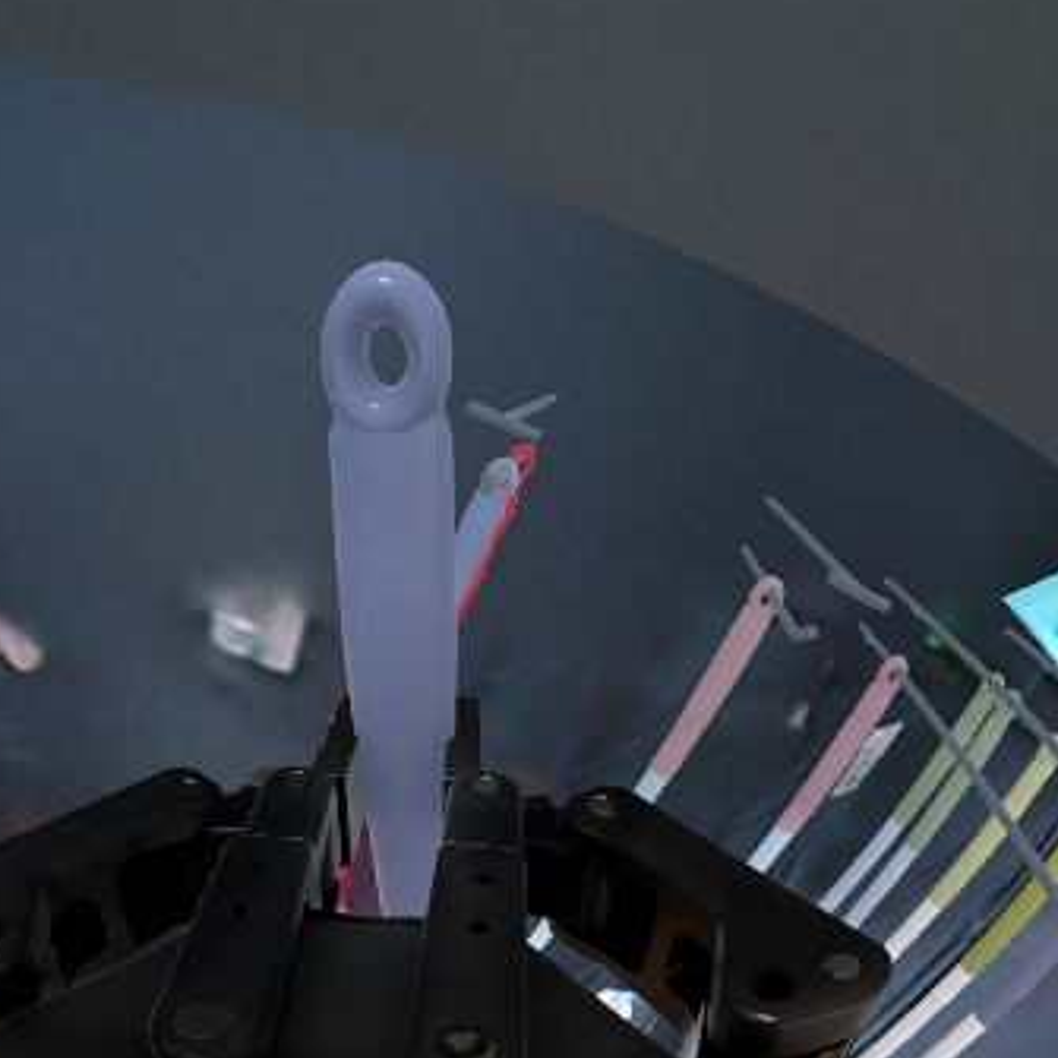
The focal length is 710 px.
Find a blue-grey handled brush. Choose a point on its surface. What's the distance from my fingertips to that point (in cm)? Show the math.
Where the fingertips would meet: pixel (412, 735), depth ≈ 15.8 cm
Blue-grey handled brush: pixel (412, 440), depth ≈ 10.9 cm
Ahead = object depth - fingertip depth = 10.9 - 15.8 = -4.9 cm
Right of the fingertips ≈ 0.3 cm
Down from the fingertips ≈ -6.1 cm
Distance = √(ahead² + right² + down²) = √((-4.9)² + 0.3² + (-6.1)²) = 7.8 cm
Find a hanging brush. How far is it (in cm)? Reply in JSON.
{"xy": [718, 677], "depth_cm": 42.7}
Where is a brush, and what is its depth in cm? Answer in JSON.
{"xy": [866, 857], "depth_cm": 51.3}
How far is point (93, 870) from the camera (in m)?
0.087
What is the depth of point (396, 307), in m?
0.100
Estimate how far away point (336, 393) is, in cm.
10.7
